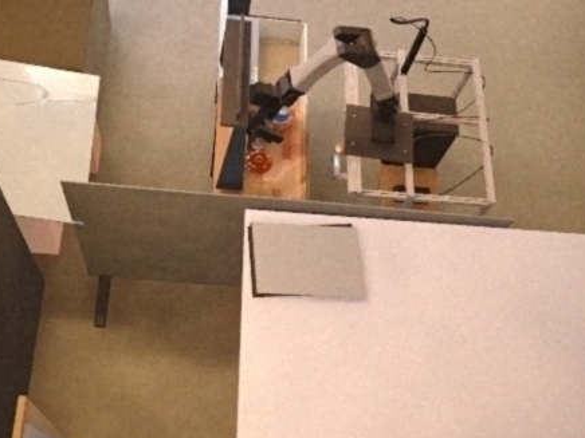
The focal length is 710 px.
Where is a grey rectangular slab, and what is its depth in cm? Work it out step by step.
Location: (282, 265)
Edges: (249, 259), (361, 259)
Size in the image = 361 - 249 = 112 px
Actual size: about 31.3 cm
Depth = focal length * actual size / size in the image = 710 * 31.3 / 112 = 198.4 cm
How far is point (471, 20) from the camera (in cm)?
331.8
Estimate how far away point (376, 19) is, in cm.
323.9
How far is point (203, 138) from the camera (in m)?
2.867
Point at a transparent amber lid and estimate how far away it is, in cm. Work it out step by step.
Location: (262, 165)
Edges: (248, 152), (267, 171)
Size in the image = sqrt((267 - 248)^2 + (171 - 152)^2) = 27 px
Actual size: about 8.5 cm
Depth = focal length * actual size / size in the image = 710 * 8.5 / 27 = 223.5 cm
